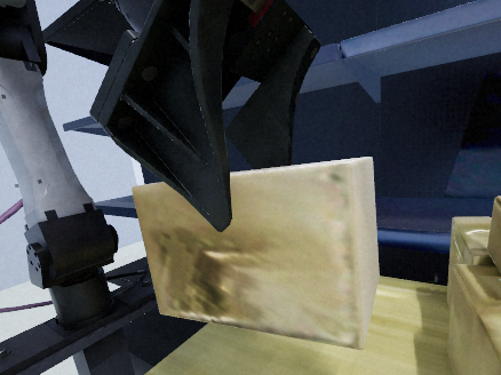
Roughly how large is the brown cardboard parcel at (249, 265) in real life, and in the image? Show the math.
Physical size: about 14.8 cm
Edge pixels: (151, 277), (378, 251)
Size in pixels = sqrt((378 - 151)^2 + (277 - 251)^2) = 228 px
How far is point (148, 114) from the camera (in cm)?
12.9
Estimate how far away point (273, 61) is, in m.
0.197
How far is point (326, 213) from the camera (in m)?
0.122
